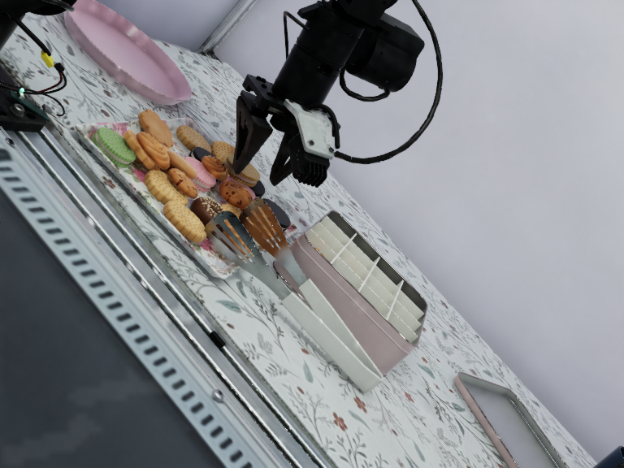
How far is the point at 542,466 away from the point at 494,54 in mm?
678

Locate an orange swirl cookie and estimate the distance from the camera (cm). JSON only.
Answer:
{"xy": [214, 162], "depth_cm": 87.0}

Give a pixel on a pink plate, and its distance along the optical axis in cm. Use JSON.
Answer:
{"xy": [126, 56], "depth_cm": 100.0}

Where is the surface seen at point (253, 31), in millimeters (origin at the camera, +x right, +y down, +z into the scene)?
(-111, -388, 1413)

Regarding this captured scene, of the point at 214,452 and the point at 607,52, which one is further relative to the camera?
the point at 607,52

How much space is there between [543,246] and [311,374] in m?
0.687

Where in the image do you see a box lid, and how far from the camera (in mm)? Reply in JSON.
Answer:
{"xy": [507, 433], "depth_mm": 1009}

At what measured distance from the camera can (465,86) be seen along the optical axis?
1289 mm

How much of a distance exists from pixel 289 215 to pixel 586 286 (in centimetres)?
55.8

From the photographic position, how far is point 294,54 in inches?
30.37

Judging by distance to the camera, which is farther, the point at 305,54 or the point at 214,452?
the point at 305,54

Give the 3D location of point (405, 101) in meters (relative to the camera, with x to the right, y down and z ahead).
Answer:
(0.167, -0.239, 1.326)

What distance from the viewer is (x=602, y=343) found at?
1247 millimetres

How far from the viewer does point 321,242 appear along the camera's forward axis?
86.6 centimetres

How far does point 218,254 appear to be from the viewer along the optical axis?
75.5 centimetres

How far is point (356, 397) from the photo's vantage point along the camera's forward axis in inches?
29.65

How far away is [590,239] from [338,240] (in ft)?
1.706

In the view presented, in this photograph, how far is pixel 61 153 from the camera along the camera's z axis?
680mm

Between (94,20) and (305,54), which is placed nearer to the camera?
(305,54)

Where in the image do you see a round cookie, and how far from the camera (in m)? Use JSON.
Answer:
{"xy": [179, 162], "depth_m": 0.788}

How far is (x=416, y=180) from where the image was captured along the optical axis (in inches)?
52.39
